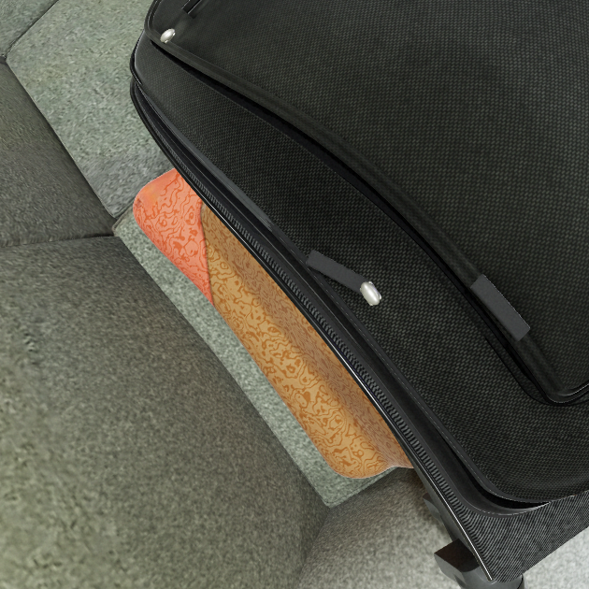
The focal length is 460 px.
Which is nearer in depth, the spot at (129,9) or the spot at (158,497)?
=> the spot at (158,497)
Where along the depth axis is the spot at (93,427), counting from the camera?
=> 0.411 m
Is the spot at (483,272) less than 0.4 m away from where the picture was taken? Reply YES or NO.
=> YES
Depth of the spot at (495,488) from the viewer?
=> 0.206 m
